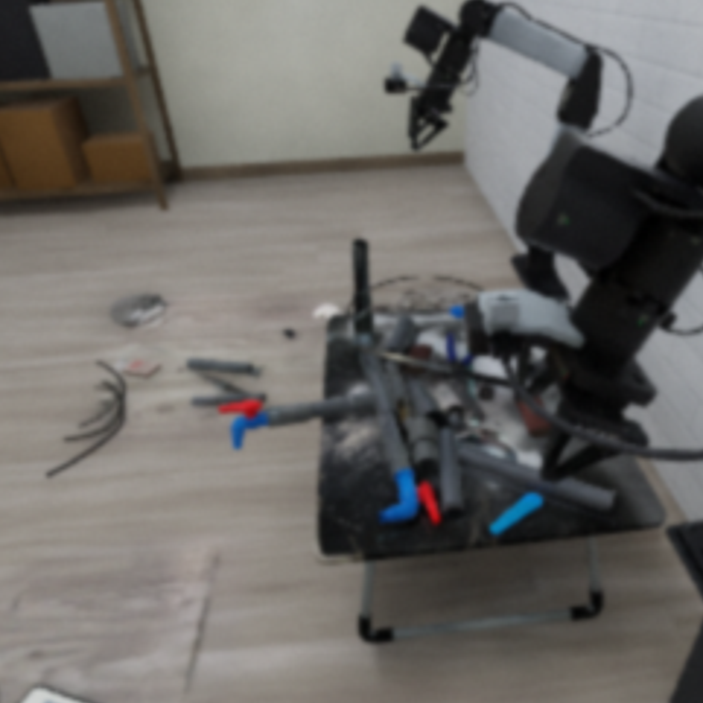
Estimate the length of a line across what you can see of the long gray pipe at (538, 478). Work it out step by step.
True size ≈ 21.3 cm
Opposite edges: (459, 452), (612, 503)
Size in pixels = √((612 - 459)² + (503 - 452)²) = 161 px
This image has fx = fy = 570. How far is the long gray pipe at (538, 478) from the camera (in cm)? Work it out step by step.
Distance from the camera = focal length · true size / size in pixels = 570 · 21.3 / 161 = 75.4 cm
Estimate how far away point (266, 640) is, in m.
0.89
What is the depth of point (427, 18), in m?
1.04
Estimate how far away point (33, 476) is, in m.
1.18
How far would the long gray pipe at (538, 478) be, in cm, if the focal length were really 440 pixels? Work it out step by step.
Distance from the camera = focal length · true size / size in pixels = 440 · 21.3 / 161 = 58.2 cm
